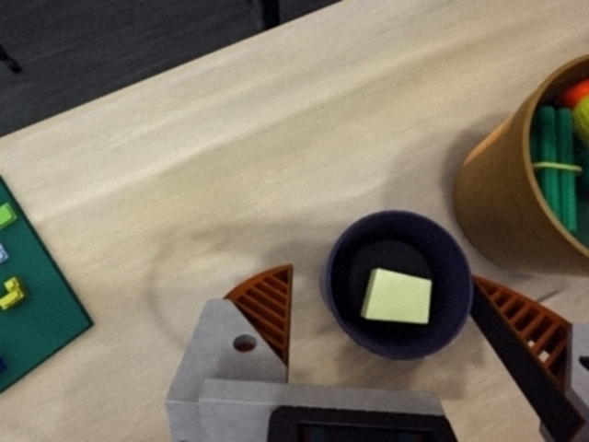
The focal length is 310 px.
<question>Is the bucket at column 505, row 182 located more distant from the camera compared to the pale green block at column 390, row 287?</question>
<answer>Yes</answer>
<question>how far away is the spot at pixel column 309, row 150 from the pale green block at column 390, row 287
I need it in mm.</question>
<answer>About 145mm</answer>
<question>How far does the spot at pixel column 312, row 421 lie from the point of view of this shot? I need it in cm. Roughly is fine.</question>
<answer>About 8cm</answer>
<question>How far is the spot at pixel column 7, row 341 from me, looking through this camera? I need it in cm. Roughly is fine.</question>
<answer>About 23cm</answer>
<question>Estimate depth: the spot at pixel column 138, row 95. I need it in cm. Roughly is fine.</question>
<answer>About 27cm</answer>
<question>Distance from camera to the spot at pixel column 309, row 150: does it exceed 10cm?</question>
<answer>Yes</answer>
